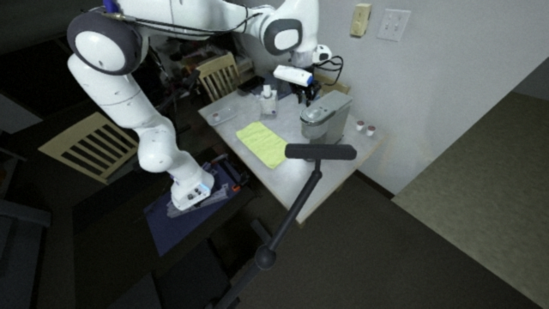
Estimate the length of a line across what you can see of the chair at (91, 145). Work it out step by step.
Real span ~ 45.6 cm
Opposite edges: (79, 170), (106, 117)
Apparent span = sqrt((106 - 79)**2 + (170 - 117)**2) = 59 px
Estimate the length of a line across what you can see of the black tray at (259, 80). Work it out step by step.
Real span ~ 23.2 cm
Opposite edges: (241, 90), (263, 77)
Apparent span = sqrt((263 - 241)**2 + (90 - 77)**2) = 26 px
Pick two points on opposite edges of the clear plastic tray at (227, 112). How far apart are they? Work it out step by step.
Real span ~ 23.4 cm
Opposite edges: (207, 121), (235, 110)
Apparent span = sqrt((235 - 207)**2 + (121 - 110)**2) = 30 px
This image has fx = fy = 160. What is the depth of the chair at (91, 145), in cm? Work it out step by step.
Depth = focal length * real span / apparent span = 160 * 45.6 / 59 = 123.7 cm
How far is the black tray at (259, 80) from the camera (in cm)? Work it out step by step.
Depth = focal length * real span / apparent span = 160 * 23.2 / 26 = 142.8 cm
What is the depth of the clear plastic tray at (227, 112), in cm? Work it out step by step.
Depth = focal length * real span / apparent span = 160 * 23.4 / 30 = 124.8 cm
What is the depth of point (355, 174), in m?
1.646
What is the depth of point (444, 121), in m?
0.836
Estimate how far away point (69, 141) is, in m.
1.230
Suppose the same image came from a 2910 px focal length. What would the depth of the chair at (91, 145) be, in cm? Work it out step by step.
Depth = focal length * real span / apparent span = 2910 * 45.6 / 59 = 2249.1 cm
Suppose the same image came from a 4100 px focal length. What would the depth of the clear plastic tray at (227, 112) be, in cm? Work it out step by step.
Depth = focal length * real span / apparent span = 4100 * 23.4 / 30 = 3198.0 cm
